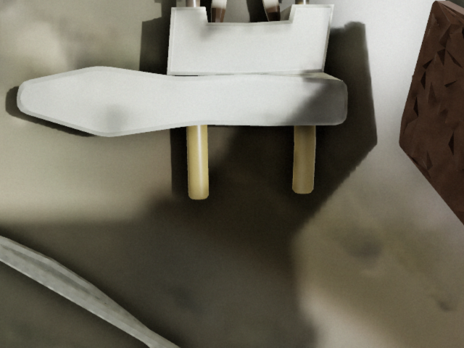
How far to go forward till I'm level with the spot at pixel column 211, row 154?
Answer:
1.0 centimeters
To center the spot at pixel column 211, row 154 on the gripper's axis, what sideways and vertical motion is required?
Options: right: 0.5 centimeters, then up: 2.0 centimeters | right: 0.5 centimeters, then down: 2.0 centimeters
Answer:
right: 0.5 centimeters, then down: 2.0 centimeters
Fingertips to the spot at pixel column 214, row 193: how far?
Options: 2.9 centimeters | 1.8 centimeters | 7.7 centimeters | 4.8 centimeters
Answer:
2.9 centimeters
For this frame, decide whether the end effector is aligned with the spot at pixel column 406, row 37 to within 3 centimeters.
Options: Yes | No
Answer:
No
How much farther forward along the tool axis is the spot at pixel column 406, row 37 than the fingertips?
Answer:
1.8 centimeters
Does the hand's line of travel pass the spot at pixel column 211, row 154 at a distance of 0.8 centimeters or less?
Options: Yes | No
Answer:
No
